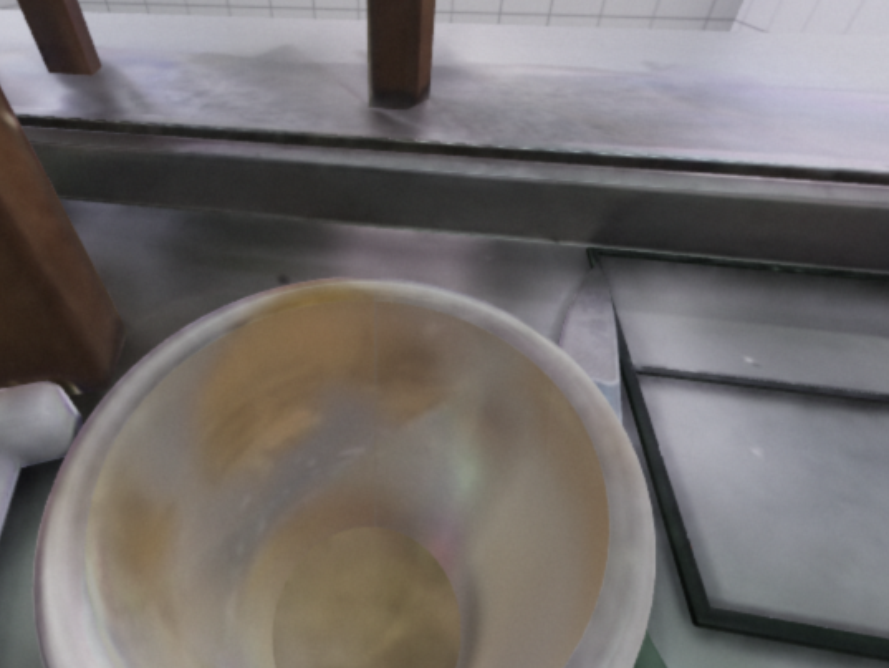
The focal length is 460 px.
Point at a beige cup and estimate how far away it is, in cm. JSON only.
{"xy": [355, 650], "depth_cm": 11.5}
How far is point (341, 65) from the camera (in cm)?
47.8
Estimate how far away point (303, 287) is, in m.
0.091
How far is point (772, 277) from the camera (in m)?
0.274
